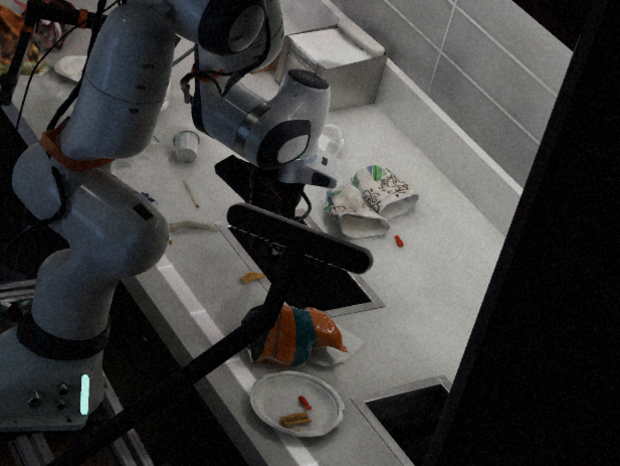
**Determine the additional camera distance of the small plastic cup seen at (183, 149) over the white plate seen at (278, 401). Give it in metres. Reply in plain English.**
The camera's distance to the small plastic cup seen at (183, 149) is greater than its distance to the white plate seen at (278, 401) by 0.45 m.

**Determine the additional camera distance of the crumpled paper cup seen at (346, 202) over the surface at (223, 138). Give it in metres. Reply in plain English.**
The camera's distance to the crumpled paper cup seen at (346, 202) is greater than its distance to the surface at (223, 138) by 0.43 m.

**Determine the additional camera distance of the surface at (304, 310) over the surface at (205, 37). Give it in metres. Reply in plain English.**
The camera's distance to the surface at (304, 310) is greater than its distance to the surface at (205, 37) by 0.46 m.

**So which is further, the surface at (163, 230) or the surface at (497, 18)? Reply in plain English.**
Between the surface at (497, 18) and the surface at (163, 230), the one that lies farther from the camera is the surface at (497, 18).

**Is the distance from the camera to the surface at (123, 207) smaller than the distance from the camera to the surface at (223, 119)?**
yes

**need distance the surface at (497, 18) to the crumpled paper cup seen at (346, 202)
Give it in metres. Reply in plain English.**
The distance of the surface at (497, 18) from the crumpled paper cup seen at (346, 202) is about 0.44 m.

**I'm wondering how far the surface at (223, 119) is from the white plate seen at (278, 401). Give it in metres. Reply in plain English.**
Going straight from the white plate seen at (278, 401) to the surface at (223, 119) covers 0.44 m.

